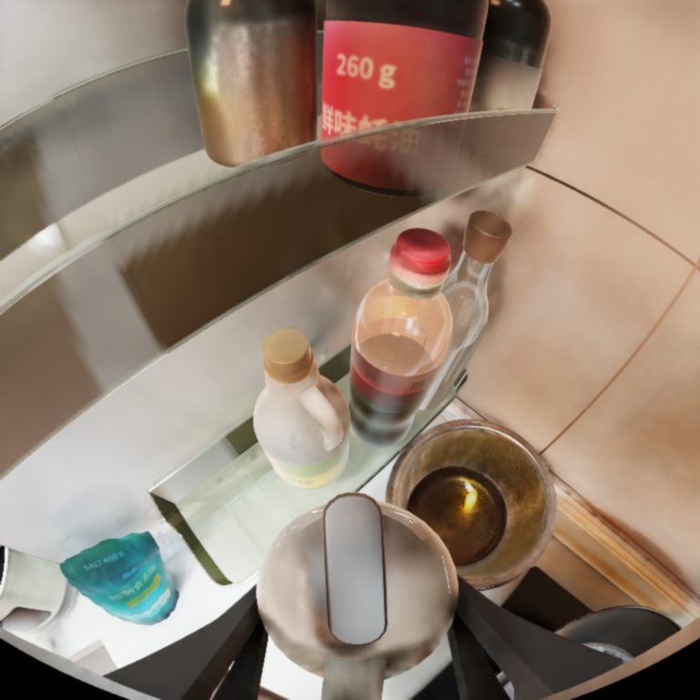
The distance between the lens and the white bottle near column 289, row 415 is 238 millimetres.
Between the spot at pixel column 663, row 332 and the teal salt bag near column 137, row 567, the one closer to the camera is the spot at pixel column 663, row 332.
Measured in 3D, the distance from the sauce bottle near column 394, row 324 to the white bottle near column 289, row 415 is 97 millimetres.
